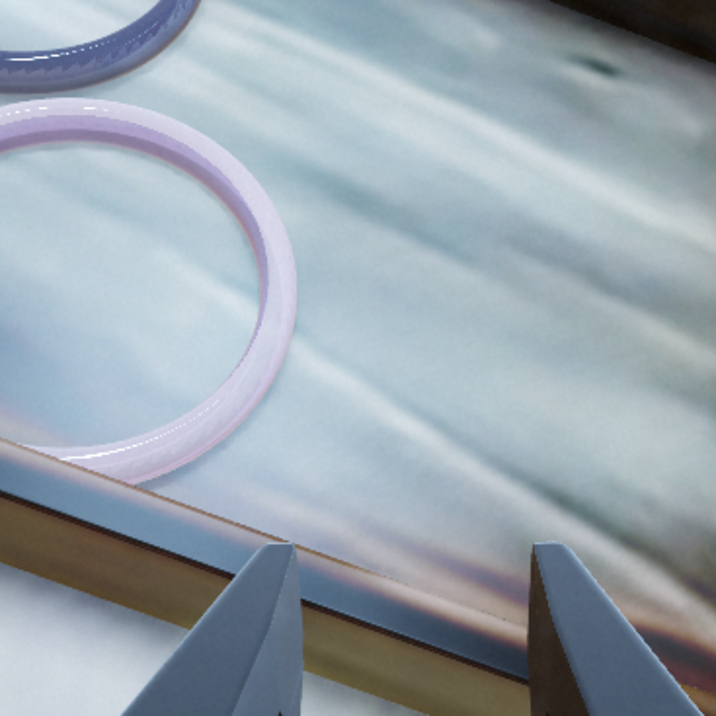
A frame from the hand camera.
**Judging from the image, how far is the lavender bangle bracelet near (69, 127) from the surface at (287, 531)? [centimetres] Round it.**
approx. 8 cm

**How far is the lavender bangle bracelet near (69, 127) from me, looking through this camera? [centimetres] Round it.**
approx. 20 cm

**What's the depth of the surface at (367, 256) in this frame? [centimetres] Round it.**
approx. 20 cm

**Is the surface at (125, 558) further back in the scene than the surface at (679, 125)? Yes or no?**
no

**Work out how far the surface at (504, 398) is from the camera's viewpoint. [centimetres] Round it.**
approx. 19 cm

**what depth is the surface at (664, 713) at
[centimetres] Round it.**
approx. 8 cm

